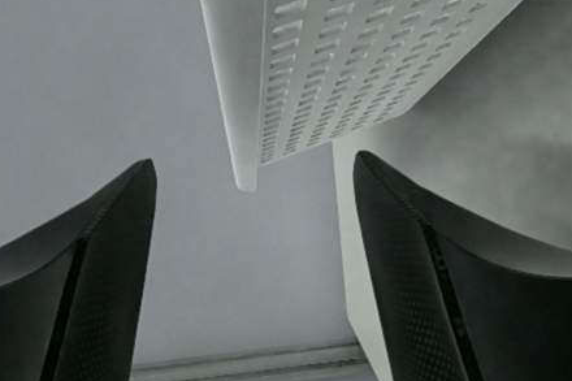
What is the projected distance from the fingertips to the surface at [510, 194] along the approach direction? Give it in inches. Approx. 0.7 inches.
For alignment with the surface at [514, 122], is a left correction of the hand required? No.
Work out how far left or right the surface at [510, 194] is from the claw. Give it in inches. Right 4.2 inches.
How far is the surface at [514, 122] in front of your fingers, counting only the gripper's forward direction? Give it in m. Approx. 0.035 meters.
